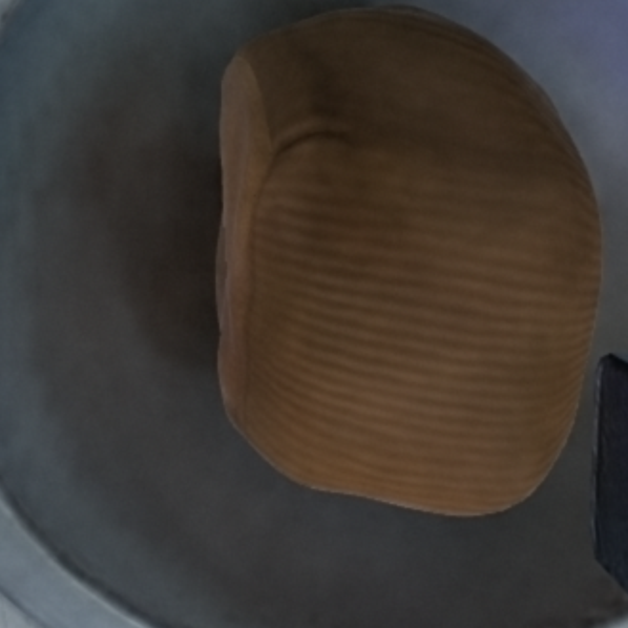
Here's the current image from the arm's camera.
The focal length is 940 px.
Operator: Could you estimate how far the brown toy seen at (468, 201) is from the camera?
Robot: 13.3 cm
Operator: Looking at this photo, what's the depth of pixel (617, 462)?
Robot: 9.9 cm
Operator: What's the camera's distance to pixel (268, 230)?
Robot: 12.9 cm
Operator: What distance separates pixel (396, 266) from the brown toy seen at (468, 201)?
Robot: 1.4 cm
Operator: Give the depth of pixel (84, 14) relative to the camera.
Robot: 14.4 cm
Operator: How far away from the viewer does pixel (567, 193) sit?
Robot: 13.7 cm
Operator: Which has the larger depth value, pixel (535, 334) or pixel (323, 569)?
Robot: Pixel (323, 569)
